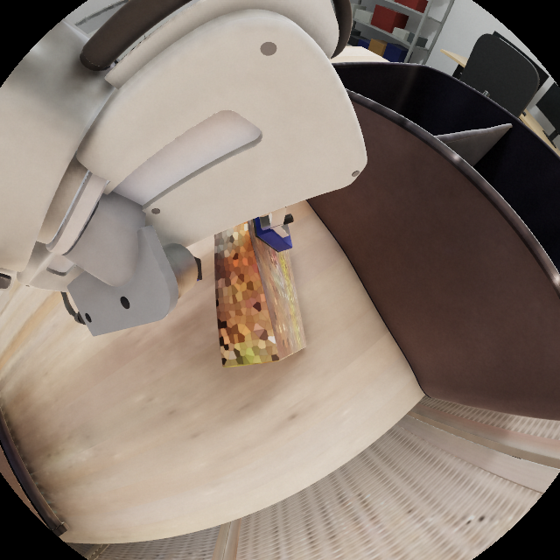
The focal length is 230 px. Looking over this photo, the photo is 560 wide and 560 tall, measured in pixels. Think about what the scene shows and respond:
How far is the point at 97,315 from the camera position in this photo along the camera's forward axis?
95mm

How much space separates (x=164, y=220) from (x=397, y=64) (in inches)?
13.92

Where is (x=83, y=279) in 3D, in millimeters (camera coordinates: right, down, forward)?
(-98, 0, 88)

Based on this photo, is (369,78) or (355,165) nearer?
(355,165)

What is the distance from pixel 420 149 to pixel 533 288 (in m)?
0.099

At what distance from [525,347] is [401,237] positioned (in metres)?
0.122

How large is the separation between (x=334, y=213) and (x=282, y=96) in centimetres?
20.5

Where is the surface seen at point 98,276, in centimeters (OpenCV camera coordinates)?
(-7.5, -0.1, 7.7)

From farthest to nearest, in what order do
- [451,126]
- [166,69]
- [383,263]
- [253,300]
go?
[451,126] > [383,263] > [253,300] > [166,69]

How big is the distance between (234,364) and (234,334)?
17mm

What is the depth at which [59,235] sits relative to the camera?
51 millimetres

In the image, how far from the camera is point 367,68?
0.611 ft

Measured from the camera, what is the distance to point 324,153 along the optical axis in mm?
64

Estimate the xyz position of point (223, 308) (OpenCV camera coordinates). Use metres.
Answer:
(-0.033, 0.017, 0.133)

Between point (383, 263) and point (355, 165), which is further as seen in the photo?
point (383, 263)

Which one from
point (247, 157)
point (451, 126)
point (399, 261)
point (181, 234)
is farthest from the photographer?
point (451, 126)

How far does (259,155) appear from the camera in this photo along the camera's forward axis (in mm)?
62

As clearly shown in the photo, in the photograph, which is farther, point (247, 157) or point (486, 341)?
point (486, 341)

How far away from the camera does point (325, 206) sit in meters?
0.248

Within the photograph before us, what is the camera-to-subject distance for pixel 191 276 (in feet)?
0.324

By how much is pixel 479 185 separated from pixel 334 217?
0.169 metres

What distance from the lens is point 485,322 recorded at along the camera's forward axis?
109 millimetres

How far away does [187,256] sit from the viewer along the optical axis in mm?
98
